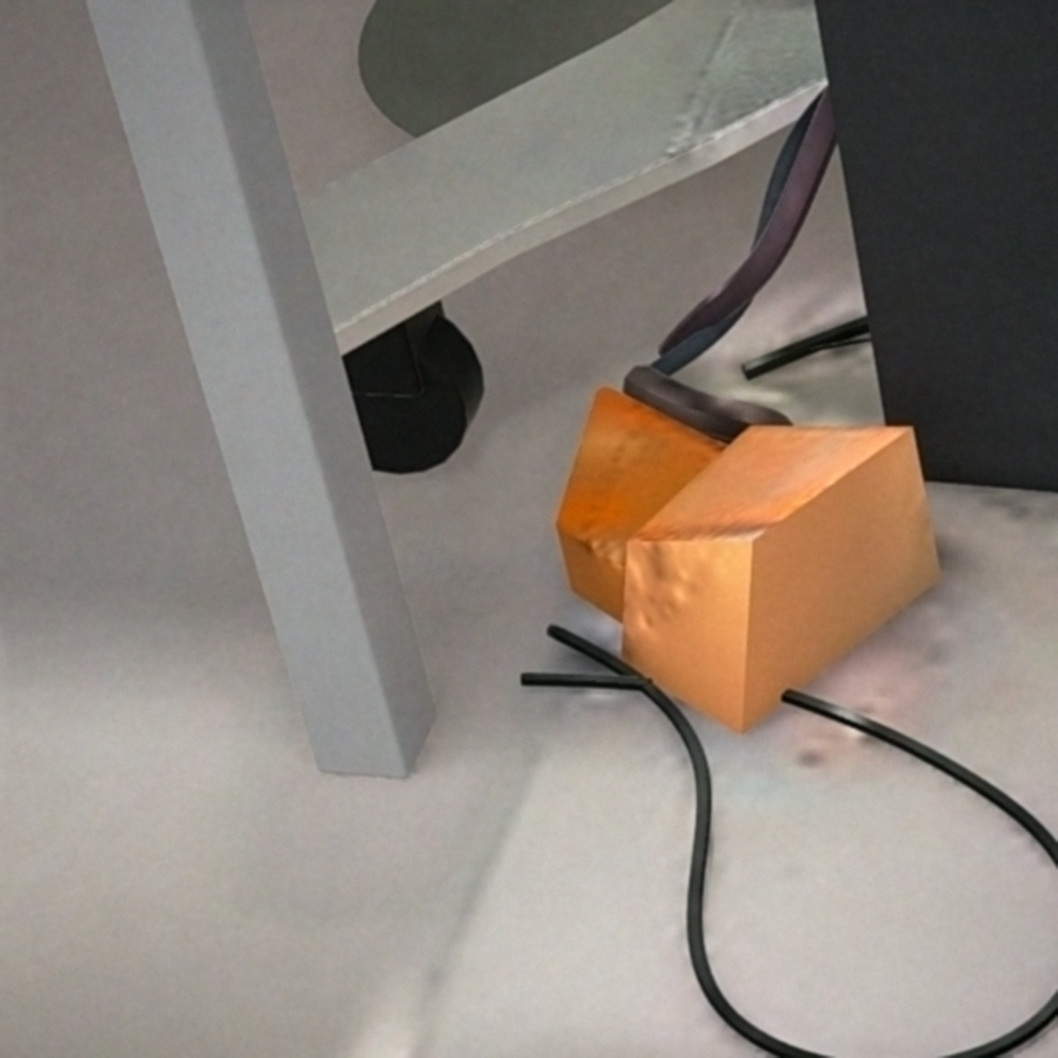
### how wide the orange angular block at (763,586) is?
0.15 meters

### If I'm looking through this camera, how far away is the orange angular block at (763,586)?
1.53 meters

